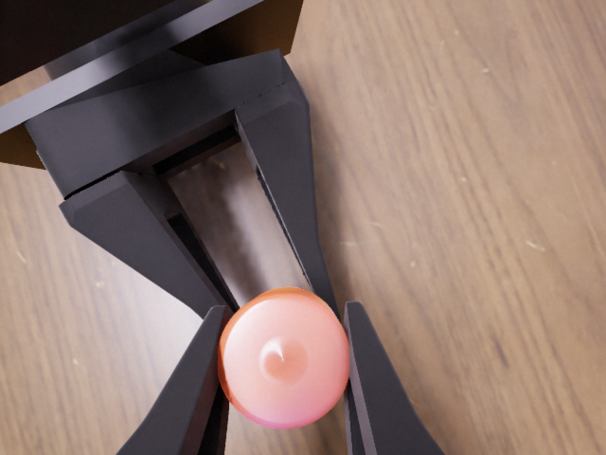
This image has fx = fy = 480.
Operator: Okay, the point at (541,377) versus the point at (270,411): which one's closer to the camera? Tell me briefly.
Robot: It looks like the point at (270,411) is nearer.
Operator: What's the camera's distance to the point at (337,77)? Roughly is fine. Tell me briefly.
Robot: Approximately 9 in.
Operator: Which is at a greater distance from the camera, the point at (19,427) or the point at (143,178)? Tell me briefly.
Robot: The point at (19,427).
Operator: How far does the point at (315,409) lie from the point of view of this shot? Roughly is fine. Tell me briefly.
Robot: About 4 in from the camera.
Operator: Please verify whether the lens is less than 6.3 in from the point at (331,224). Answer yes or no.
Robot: No
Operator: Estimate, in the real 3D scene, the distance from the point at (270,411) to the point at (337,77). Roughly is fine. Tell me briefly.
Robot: Around 7 in, point to point.
